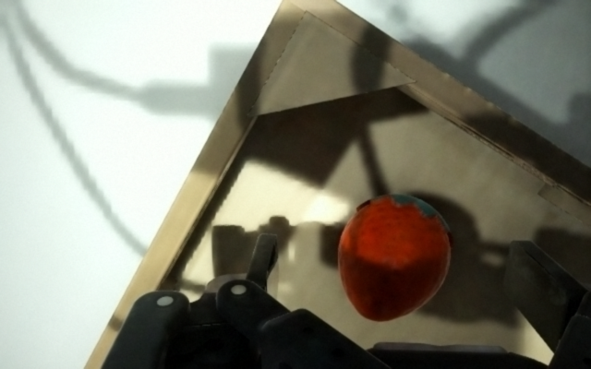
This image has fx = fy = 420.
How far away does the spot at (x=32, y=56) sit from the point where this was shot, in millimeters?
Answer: about 172 mm
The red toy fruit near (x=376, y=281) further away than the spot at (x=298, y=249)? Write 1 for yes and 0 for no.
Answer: 0
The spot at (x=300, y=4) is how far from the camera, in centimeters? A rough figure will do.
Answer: about 11 cm
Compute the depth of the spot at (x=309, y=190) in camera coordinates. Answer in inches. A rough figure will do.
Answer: about 7 in
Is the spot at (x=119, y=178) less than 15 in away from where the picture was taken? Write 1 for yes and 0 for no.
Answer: 1
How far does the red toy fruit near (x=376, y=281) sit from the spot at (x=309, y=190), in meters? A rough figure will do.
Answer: about 0.05 m
